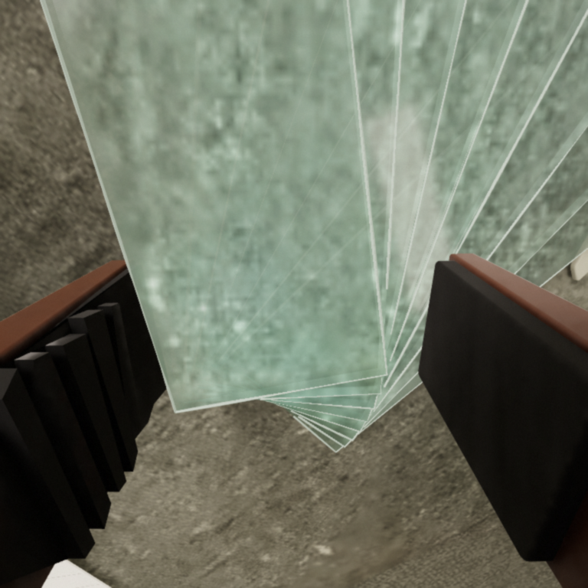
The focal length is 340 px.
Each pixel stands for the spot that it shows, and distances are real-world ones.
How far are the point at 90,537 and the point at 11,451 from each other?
0.057 ft

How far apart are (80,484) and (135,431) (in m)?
0.02

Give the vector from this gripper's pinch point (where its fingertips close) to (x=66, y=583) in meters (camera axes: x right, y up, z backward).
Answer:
(-0.084, -0.101, -0.058)

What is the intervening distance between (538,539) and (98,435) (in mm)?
53

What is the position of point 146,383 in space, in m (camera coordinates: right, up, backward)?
(-0.026, -0.016, -0.060)

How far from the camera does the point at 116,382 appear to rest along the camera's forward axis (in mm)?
47

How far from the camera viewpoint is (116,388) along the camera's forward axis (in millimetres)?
47

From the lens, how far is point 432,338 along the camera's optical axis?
6.3 cm

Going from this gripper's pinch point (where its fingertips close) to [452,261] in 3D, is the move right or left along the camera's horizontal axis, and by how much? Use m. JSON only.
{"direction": "right", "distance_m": 0.028}

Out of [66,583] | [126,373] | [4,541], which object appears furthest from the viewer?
[66,583]

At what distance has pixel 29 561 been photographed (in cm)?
3.4

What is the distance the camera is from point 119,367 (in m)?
0.05

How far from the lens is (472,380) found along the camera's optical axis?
4.9 centimetres

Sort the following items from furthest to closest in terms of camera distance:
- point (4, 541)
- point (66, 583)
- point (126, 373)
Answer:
point (66, 583), point (126, 373), point (4, 541)

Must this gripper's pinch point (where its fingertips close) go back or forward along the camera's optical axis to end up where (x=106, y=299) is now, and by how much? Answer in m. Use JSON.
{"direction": "back", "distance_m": 0.018}

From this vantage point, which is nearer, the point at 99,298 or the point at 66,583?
the point at 99,298

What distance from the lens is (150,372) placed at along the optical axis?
2.43 inches

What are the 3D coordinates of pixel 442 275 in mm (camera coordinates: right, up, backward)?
(26, 3, -58)

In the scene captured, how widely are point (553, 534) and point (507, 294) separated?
0.090 feet

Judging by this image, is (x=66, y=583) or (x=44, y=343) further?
(x=66, y=583)

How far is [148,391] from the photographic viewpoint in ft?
0.20

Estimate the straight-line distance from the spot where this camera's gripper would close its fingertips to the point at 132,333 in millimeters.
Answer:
29

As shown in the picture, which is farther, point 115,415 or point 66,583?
point 66,583

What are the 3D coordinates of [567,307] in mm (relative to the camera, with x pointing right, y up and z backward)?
(33, -2, -40)

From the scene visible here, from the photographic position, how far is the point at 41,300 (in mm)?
45
